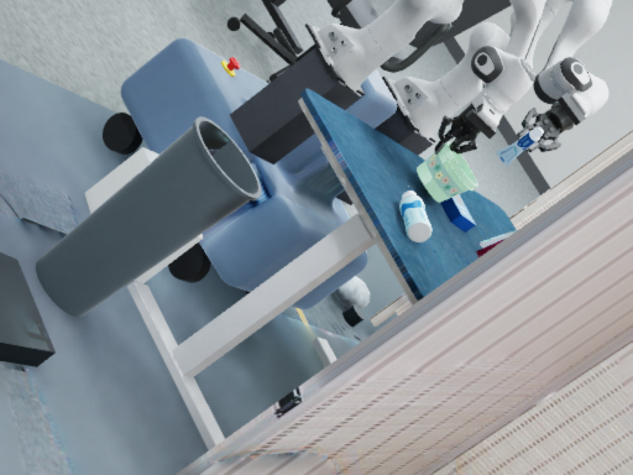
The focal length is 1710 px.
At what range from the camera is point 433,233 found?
15.080 ft

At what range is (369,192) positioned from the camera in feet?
14.106

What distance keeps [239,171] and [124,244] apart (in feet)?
1.142

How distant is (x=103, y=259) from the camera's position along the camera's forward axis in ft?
13.705

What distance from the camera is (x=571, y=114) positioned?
15.765 feet

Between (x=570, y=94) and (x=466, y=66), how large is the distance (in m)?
0.413

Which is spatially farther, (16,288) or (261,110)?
(261,110)

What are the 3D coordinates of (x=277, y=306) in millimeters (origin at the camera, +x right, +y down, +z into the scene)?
(-101, 178, 4446)

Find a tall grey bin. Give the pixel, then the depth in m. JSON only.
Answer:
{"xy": [148, 215], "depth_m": 4.123}

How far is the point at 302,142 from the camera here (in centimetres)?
495.9

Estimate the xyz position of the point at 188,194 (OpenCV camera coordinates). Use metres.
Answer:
(-0.305, -0.102, 4.089)

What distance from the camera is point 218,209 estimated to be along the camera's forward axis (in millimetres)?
4121

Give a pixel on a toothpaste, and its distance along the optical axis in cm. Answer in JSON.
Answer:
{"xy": [507, 154], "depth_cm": 485.6}

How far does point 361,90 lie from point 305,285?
0.743 meters

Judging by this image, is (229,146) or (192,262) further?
(192,262)

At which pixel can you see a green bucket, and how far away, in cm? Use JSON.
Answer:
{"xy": [456, 179], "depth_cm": 470.8}

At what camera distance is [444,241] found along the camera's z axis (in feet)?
15.226

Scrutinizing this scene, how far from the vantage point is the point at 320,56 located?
15.838ft

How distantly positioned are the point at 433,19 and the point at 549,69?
15.82 inches

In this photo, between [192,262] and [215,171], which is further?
[192,262]
